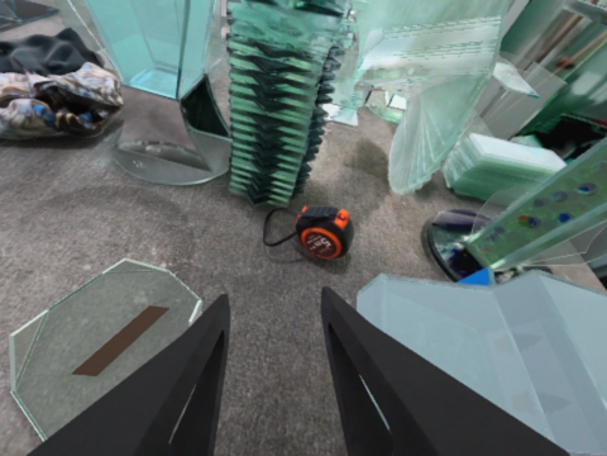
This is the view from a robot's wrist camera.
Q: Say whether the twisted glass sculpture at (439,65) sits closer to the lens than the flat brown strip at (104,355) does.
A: no
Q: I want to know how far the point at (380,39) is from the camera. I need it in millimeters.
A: 332 millimeters
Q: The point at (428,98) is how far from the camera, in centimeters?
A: 33.9 centimeters
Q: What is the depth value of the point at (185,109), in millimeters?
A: 401 millimeters
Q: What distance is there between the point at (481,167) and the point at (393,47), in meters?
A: 0.261 meters
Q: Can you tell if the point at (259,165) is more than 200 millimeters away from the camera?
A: yes
